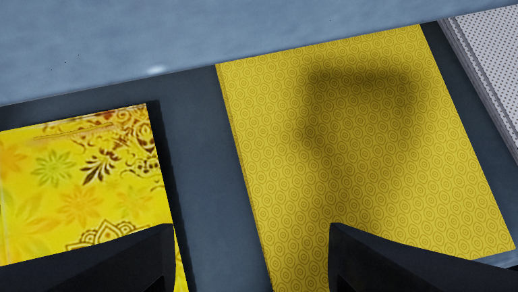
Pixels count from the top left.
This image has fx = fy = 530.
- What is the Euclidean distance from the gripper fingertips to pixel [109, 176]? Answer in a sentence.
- It measures 14.4 inches.
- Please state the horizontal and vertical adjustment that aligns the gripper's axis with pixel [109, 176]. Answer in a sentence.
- You'd move 5.2 inches left and 4.6 inches down.
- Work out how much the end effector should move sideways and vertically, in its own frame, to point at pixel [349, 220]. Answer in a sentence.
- It's 3.2 inches right and 5.8 inches down.
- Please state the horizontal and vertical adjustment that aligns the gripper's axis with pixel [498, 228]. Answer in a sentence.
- Move 8.2 inches right and 6.0 inches down.
